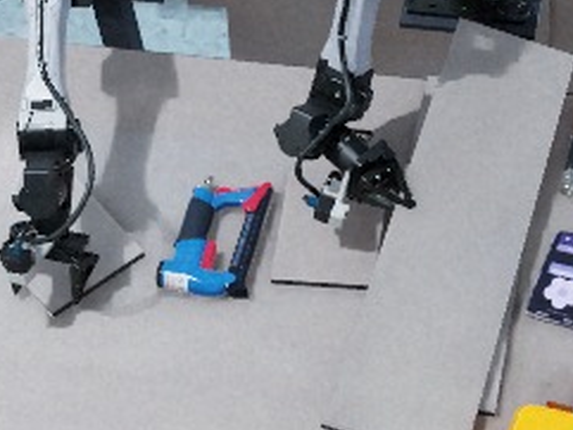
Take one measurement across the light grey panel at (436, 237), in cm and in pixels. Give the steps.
Real size ≈ 19.9 cm
Endpoints: (390, 222), (518, 265)
Size in the image = √((518 − 390)² + (265 − 222)²) = 135 px
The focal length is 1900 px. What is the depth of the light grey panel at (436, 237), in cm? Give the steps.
Distance from the camera = focal length × real size / size in the image = 1900 × 19.9 / 135 = 280.1 cm
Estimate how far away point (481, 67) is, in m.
2.964
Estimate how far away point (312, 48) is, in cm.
407.3
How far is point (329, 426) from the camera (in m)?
2.609
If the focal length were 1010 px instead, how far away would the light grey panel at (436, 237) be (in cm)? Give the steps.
Distance from the camera = focal length × real size / size in the image = 1010 × 19.9 / 135 = 148.9 cm
